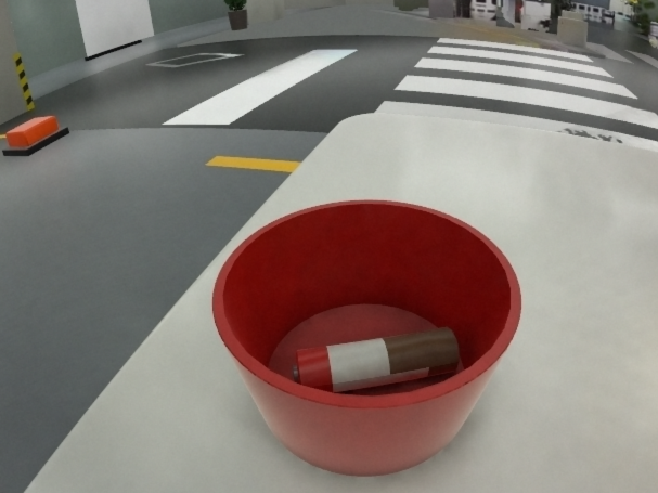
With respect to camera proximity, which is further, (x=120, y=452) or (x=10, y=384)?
(x=10, y=384)

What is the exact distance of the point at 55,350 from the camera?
39.97 inches

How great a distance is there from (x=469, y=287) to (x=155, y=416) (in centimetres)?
10.9

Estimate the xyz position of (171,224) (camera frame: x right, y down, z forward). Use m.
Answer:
(-0.605, -0.085, 1.550)

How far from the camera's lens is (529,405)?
0.119 m

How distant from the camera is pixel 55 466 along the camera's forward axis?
103mm

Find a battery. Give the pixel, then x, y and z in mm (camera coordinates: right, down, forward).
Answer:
(410, 363), at (24, 34, 119)

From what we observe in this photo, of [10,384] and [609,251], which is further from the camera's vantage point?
[10,384]

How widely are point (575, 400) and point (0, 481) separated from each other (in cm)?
111.3

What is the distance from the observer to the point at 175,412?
124 mm

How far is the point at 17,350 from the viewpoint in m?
1.008

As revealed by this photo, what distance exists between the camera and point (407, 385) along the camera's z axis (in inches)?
4.93

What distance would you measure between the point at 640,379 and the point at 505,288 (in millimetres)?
78

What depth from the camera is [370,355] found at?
119 mm

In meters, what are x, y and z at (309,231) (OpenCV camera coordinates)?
(-0.006, -0.005, 0.138)

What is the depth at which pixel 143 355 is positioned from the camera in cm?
14.4

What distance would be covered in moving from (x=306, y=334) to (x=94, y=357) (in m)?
1.094

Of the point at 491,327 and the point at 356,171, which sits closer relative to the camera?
the point at 491,327
